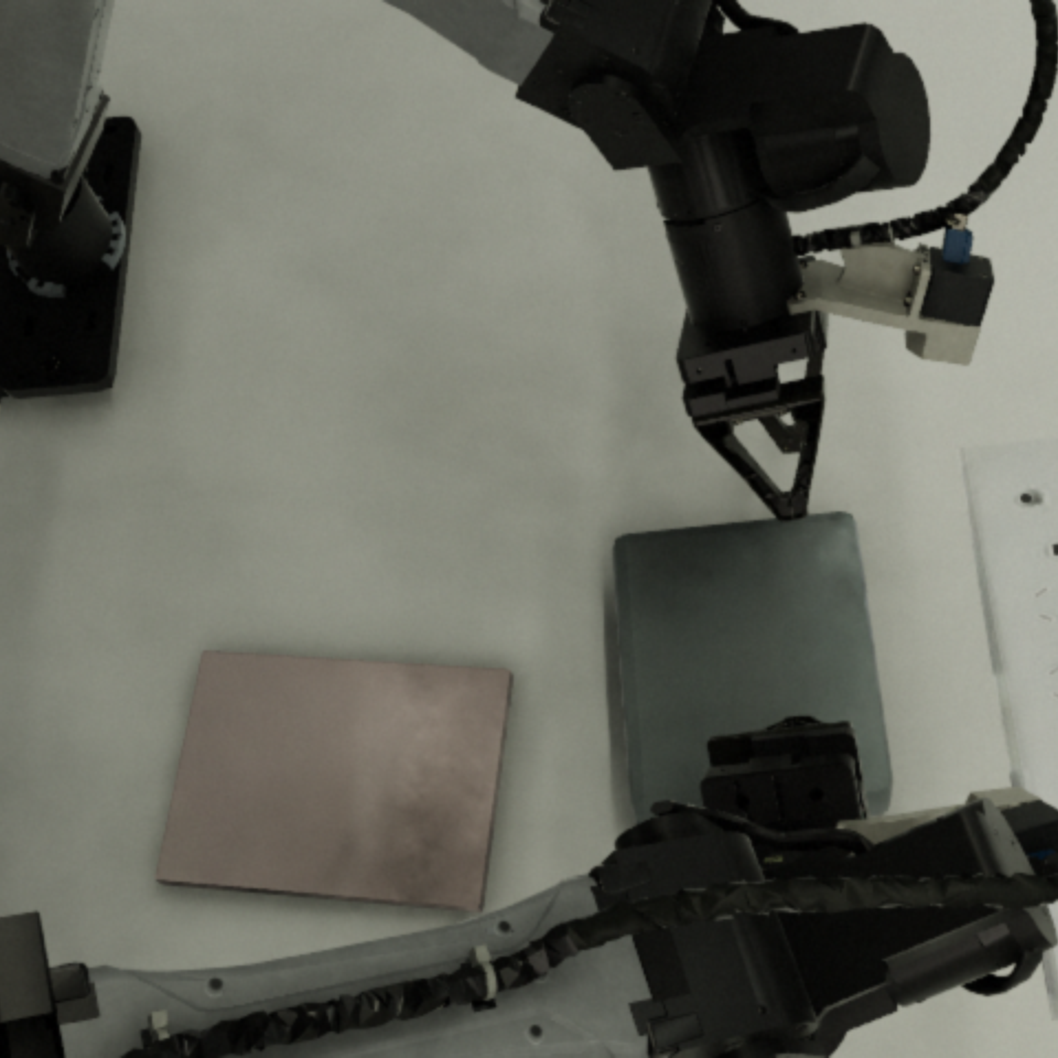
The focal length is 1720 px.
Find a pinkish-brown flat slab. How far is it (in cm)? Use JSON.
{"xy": [311, 750], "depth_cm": 92.1}
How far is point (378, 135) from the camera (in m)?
1.107
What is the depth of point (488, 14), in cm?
70.5
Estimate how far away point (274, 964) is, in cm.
50.1
